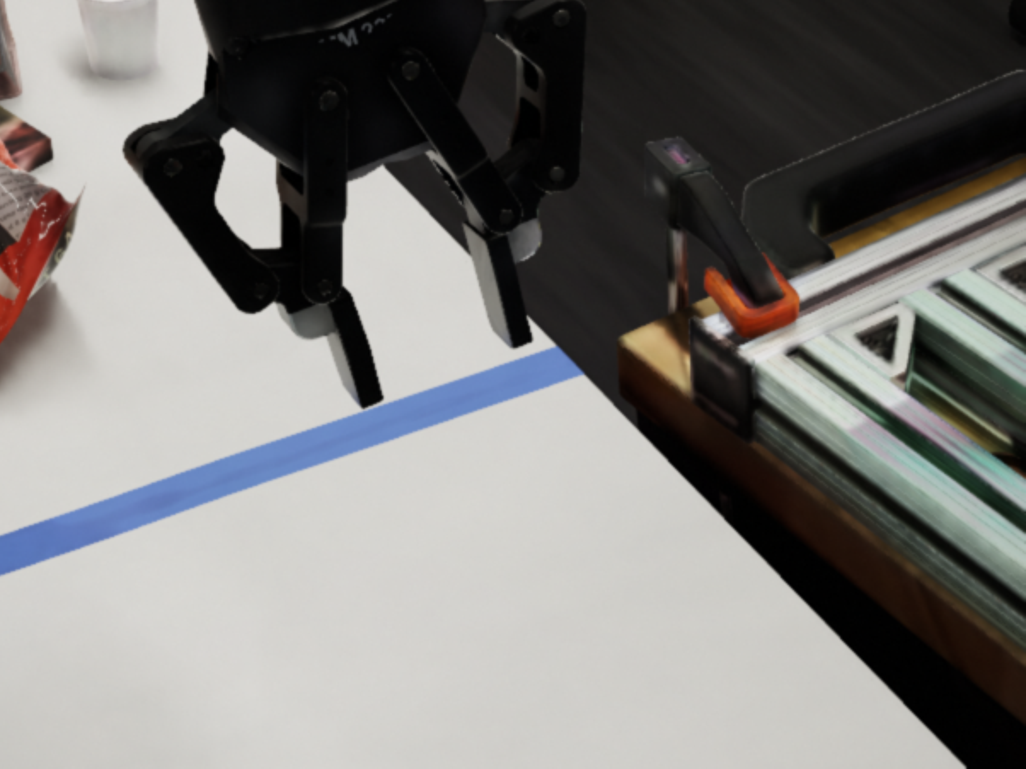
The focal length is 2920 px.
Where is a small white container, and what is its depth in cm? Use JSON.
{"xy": [130, 40], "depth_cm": 144.3}
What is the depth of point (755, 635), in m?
1.095
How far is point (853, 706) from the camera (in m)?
1.060
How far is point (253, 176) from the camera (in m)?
1.377
